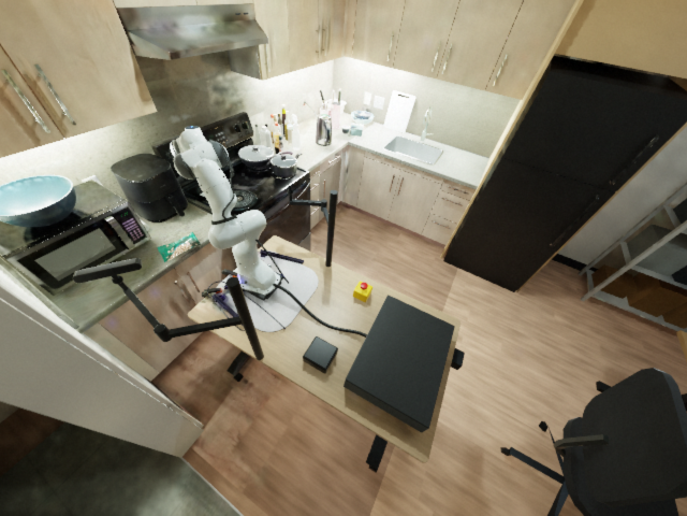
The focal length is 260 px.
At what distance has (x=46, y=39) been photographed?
0.94m

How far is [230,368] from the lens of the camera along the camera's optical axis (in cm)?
180.2

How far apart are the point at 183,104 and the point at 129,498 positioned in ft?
7.58

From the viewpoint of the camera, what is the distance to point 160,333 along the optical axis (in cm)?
82.8

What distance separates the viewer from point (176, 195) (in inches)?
64.03

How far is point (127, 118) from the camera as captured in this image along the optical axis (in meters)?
1.24

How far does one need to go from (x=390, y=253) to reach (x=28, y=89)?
2577 millimetres

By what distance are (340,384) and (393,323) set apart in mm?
360

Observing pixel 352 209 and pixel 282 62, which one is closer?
pixel 282 62

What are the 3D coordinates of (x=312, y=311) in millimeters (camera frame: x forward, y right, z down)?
(1354, -154, 274)

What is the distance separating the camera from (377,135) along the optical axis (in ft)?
9.12

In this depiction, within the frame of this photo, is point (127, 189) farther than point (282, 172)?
No

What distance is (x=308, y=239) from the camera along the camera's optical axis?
256.7 cm

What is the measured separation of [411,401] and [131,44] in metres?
1.89

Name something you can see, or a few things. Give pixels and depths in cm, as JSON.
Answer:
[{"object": "large blue bowl", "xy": [46, 210], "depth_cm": 107.4}, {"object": "black air fryer", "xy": [158, 197], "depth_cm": 153.2}, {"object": "cabinet door", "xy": [59, 65], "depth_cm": 98.6}]

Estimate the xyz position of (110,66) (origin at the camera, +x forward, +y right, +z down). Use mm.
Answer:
(1108, -978, -805)

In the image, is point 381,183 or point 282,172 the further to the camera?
point 381,183

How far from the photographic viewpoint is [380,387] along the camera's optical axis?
1.04 m
